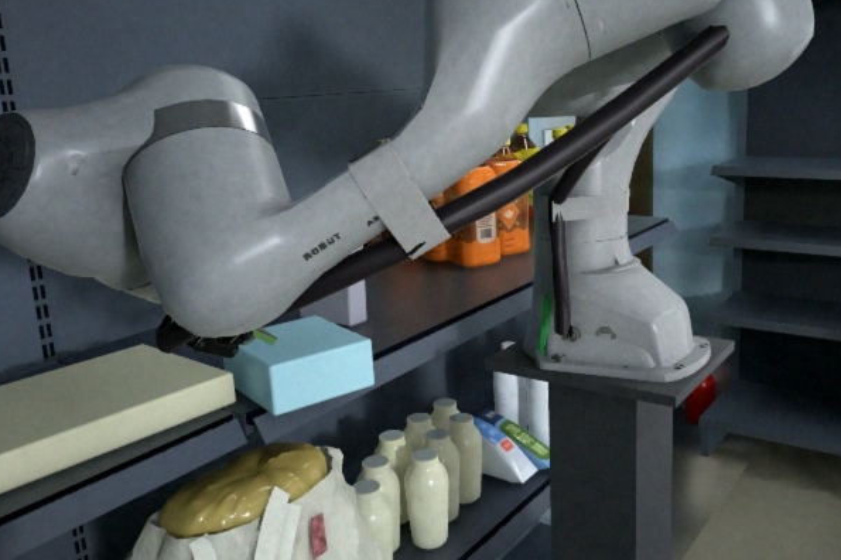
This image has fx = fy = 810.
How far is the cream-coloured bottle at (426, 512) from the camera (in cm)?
123.1
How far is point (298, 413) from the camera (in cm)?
87.9
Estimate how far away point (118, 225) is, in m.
0.520
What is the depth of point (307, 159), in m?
1.364
